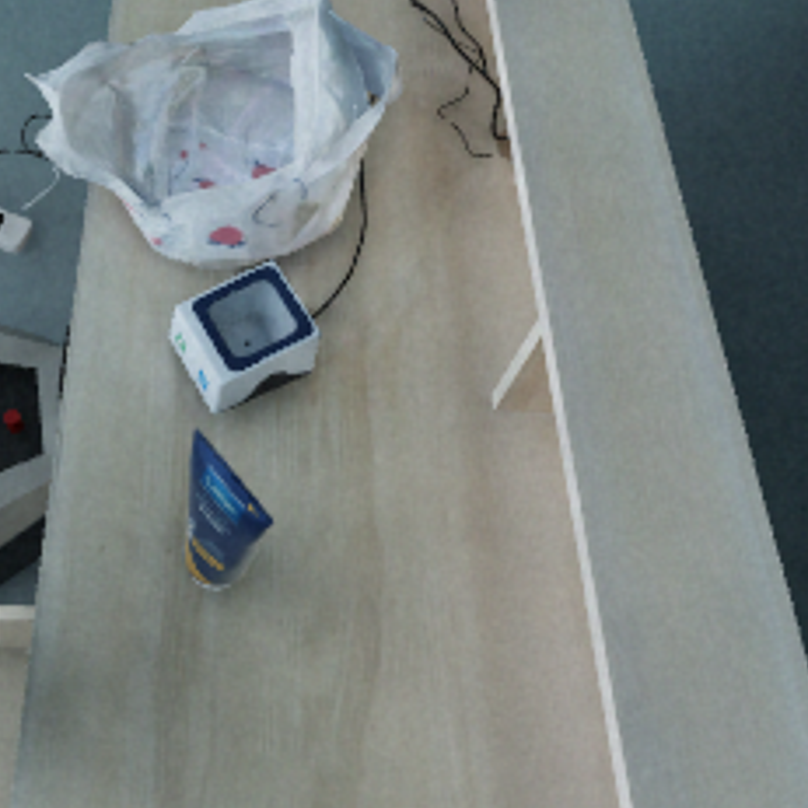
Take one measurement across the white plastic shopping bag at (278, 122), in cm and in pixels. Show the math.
Actual span ≈ 33.7 cm
Edge pixels: (76, 178), (401, 89)
Span in pixels = √((401 − 76)² + (178 − 89)²) = 337 px
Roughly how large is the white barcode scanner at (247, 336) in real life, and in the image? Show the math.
Actual span ≈ 12.5 cm
Edge pixels: (185, 366), (303, 310)
Span in pixels = √((303 − 185)² + (366 − 310)²) = 131 px
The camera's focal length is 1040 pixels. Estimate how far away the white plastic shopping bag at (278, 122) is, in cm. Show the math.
Distance = focal length × actual span / span in pixels = 1040 × 33.7 / 337 = 104.0 cm
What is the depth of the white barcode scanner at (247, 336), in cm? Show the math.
Distance = focal length × actual span / span in pixels = 1040 × 12.5 / 131 = 99.2 cm
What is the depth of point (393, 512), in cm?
94.8
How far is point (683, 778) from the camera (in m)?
0.68
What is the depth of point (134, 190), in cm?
106.3
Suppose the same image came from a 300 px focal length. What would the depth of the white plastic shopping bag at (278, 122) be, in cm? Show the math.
Distance = focal length × actual span / span in pixels = 300 × 33.7 / 337 = 30.0 cm
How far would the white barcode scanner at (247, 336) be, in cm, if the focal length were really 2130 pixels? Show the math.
Distance = focal length × actual span / span in pixels = 2130 × 12.5 / 131 = 203.2 cm
